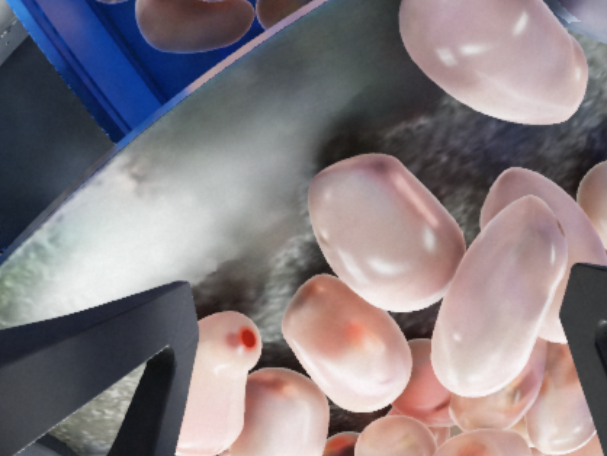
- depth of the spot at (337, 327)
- 9.9 inches
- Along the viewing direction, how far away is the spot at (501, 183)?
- 9.2 inches
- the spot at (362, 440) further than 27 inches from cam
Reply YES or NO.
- NO
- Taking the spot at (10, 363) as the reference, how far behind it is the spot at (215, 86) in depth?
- 6.9 inches
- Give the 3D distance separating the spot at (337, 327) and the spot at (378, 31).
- 6.6 inches
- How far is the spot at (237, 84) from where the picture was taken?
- 8.3 inches
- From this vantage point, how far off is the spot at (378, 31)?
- 8.3 inches
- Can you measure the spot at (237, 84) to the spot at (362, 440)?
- 10.3 inches
